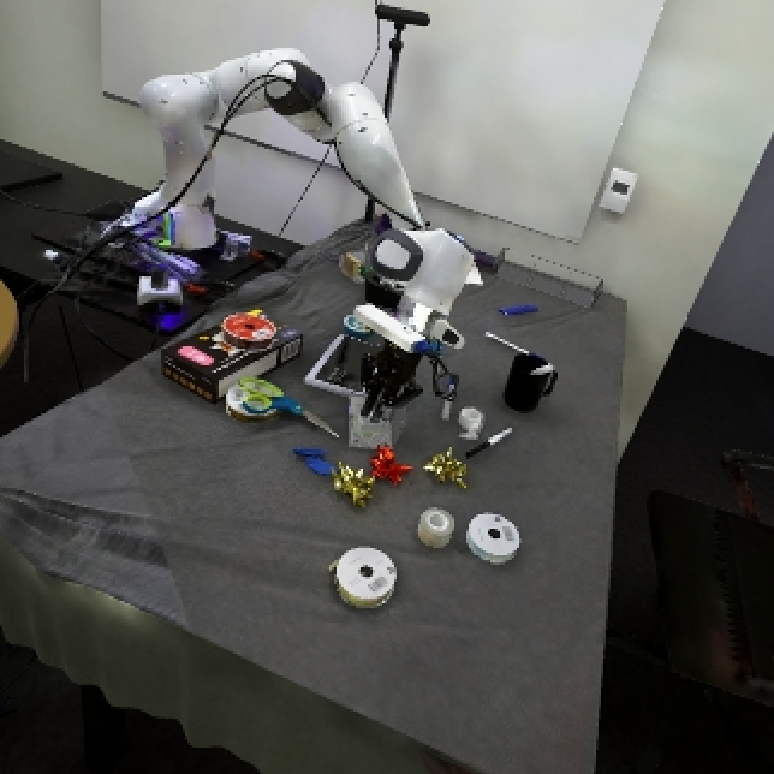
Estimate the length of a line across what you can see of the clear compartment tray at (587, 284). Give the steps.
True size ≈ 33.3 cm
Edge pixels: (495, 260), (600, 295)
Size in the image = √((600 - 495)² + (295 - 260)²) = 111 px
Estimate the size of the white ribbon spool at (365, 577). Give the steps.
True size ≈ 8.3 cm
Edge pixels: (351, 550), (379, 605)
Size in the image = √((379 - 351)² + (605 - 550)²) = 62 px
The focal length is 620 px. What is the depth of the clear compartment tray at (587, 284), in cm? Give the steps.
Distance from the camera = focal length × true size / size in the image = 620 × 33.3 / 111 = 186.0 cm
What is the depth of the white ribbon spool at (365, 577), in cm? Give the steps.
Distance from the camera = focal length × true size / size in the image = 620 × 8.3 / 62 = 83.0 cm
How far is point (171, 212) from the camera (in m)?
1.43
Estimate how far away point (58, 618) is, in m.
0.81
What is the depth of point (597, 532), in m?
1.04
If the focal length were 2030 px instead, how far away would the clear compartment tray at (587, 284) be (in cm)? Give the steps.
Distance from the camera = focal length × true size / size in the image = 2030 × 33.3 / 111 = 609.0 cm
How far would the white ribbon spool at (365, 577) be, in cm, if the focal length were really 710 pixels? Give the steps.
Distance from the camera = focal length × true size / size in the image = 710 × 8.3 / 62 = 95.0 cm
